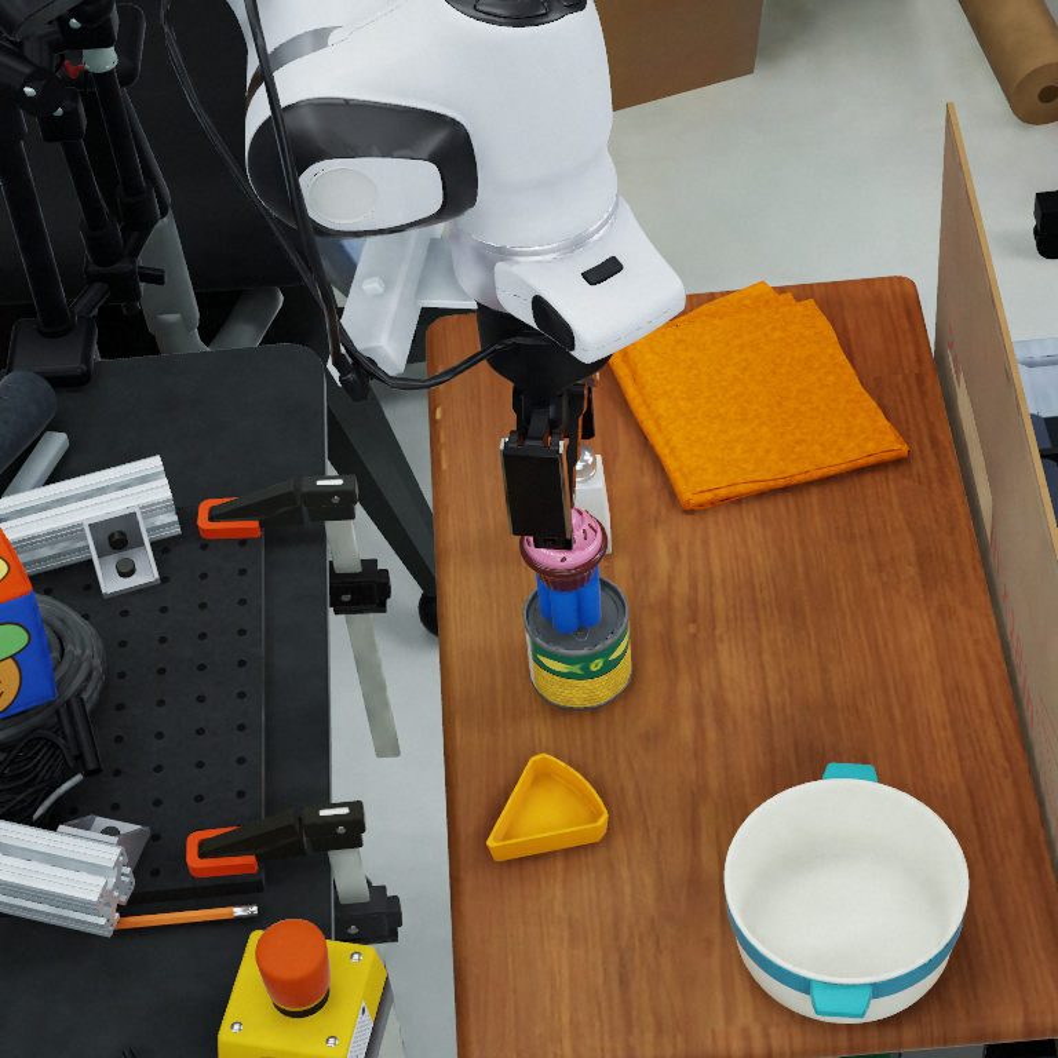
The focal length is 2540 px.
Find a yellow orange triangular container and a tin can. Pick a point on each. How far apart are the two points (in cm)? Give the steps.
Yellow orange triangular container: pixel (554, 810), depth ≈ 150.0 cm
Tin can: pixel (605, 677), depth ≈ 153.5 cm
Difference across the image ≈ 8.3 cm
Depth difference = 153.5 - 150.0 = 3.5 cm
Distance = sqrt(difference across the image^2 + depth difference^2) = sqrt(8.3^2 + 3.5^2) = 9.0 cm
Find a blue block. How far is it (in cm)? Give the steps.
Pixel: (566, 610)
Edge pixels: (538, 605), (600, 597)
Apparent size = sqrt((600 - 538)^2 + (605 - 597)^2) = 63 px
Actual size ≈ 3.9 cm
Distance = focal length * actual size / apparent size = 2540 * 3.9 / 63 = 157.2 cm
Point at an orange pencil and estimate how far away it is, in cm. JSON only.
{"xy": [239, 914], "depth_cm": 148.5}
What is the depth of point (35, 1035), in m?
1.447
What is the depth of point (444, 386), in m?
1.747
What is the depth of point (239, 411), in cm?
176.9
